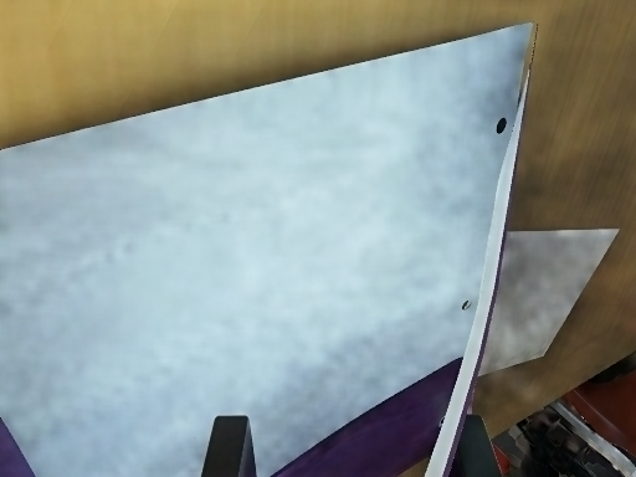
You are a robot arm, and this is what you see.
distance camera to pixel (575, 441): 42.1 cm
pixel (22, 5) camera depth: 10.8 cm
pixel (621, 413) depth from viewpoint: 130.8 cm
